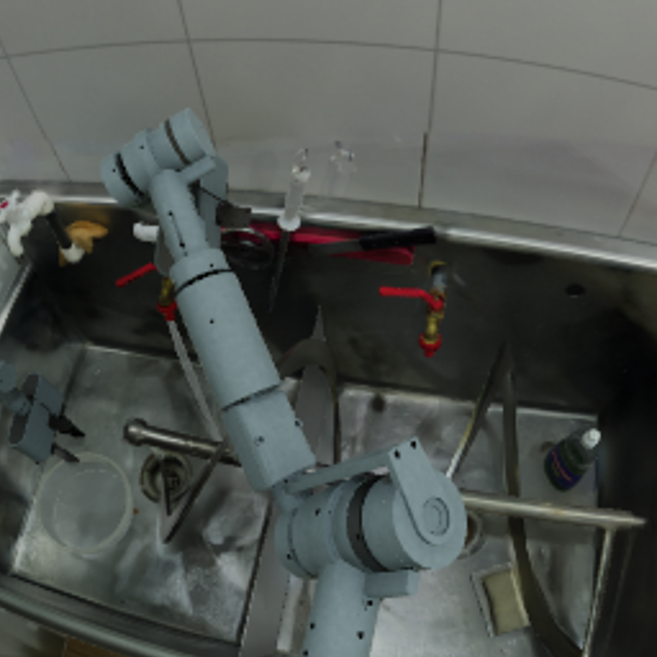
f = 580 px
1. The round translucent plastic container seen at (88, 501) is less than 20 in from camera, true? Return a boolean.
False
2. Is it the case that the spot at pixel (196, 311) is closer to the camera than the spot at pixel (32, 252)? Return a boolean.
True
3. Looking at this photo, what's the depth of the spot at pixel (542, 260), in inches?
31.8
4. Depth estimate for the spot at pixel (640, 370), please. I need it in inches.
39.2
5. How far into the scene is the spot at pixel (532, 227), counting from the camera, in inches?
31.8
